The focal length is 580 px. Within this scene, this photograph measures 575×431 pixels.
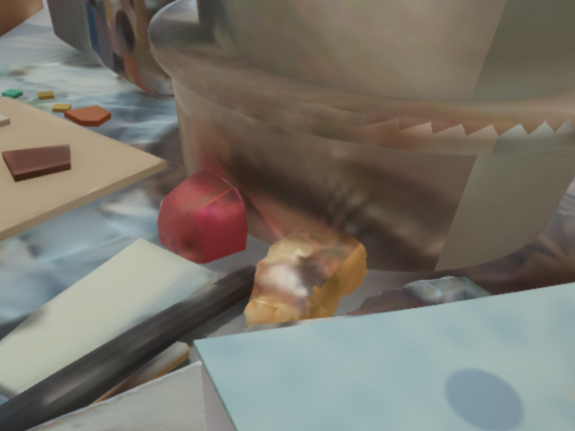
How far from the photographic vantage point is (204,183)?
0.27m

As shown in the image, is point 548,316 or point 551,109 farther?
point 551,109

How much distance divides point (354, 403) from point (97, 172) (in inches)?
8.75

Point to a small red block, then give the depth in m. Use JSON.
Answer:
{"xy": [216, 213], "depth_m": 0.258}

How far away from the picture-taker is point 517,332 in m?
0.17

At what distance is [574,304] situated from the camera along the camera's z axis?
7.31 inches

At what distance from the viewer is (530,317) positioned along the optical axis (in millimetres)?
179

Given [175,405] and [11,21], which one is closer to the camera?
[175,405]

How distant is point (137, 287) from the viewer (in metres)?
0.24

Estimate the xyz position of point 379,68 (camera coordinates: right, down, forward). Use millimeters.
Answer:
(35, -56, 222)

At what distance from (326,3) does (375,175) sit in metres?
0.07

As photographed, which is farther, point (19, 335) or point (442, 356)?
point (19, 335)

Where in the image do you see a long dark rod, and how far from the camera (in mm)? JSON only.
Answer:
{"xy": [108, 368], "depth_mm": 198}

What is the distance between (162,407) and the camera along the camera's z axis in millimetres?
186

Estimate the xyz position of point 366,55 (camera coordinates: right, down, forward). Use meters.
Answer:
(0.030, -0.060, 0.220)

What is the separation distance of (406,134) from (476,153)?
0.03 m

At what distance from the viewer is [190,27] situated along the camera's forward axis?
285 millimetres

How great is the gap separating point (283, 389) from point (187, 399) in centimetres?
5.9

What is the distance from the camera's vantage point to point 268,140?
239 mm
